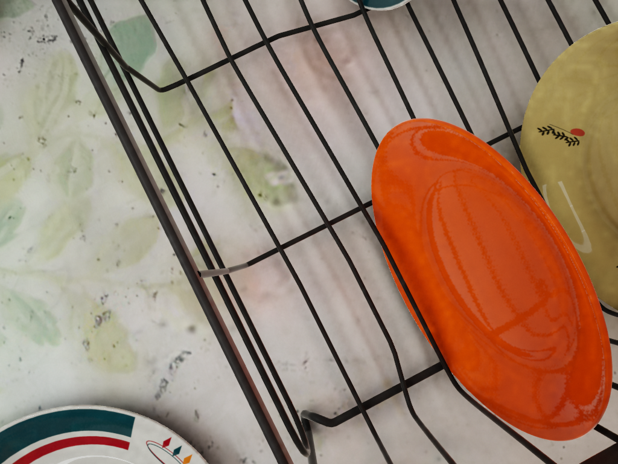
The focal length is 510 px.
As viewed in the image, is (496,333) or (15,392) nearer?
(496,333)

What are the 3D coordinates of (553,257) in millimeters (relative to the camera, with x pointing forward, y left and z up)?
(192, -92, -10)

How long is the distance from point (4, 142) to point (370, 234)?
0.763 feet

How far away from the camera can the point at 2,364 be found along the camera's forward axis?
302 millimetres

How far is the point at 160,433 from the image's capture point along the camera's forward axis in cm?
28.4

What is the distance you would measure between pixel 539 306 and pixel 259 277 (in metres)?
0.162

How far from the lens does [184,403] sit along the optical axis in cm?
30.5

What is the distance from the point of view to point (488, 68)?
0.328m

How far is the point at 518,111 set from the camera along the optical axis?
0.327 m

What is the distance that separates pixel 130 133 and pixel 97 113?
0.159 meters

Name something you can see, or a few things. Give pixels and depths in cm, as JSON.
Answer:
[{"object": "orange plate", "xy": [441, 179], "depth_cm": 24.2}, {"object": "black wire dish rack", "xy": [264, 420], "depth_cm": 16.6}]

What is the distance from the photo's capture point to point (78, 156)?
1.026 feet

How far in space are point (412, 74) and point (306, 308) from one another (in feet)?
0.536

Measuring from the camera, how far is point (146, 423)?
28.4 cm

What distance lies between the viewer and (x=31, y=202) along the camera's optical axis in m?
0.310

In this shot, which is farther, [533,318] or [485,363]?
[485,363]

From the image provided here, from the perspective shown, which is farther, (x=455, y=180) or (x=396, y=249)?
(x=396, y=249)

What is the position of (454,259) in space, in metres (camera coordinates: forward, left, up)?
(0.259, -0.074, -0.014)
